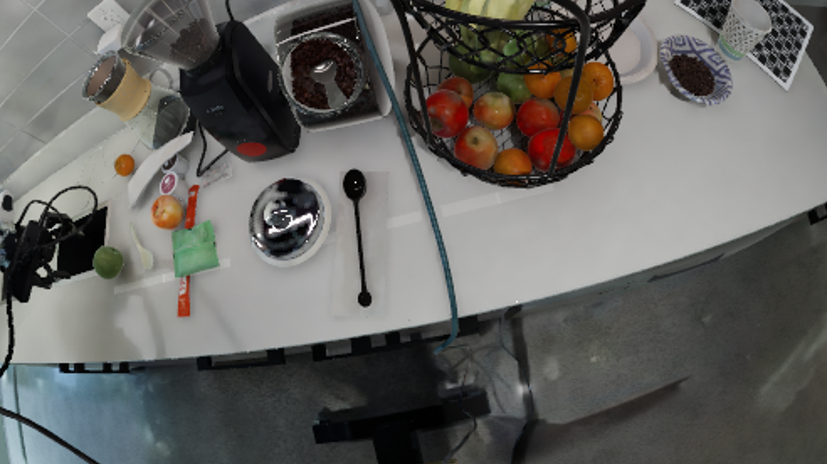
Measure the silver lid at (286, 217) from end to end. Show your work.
Actual size ≈ 12.5 cm
Edge pixels: (268, 255), (304, 183)
Size in the image = √((304 − 268)² + (255 − 183)²) = 80 px
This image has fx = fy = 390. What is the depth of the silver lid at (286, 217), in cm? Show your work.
Distance = focal length × actual size ÷ size in the image = 390 × 12.5 ÷ 80 = 60.9 cm
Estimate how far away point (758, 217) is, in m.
0.426
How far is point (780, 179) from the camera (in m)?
0.423
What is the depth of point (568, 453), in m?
1.106
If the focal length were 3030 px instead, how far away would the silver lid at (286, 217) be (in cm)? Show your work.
Distance = focal length × actual size ÷ size in the image = 3030 × 12.5 ÷ 80 = 473.4 cm
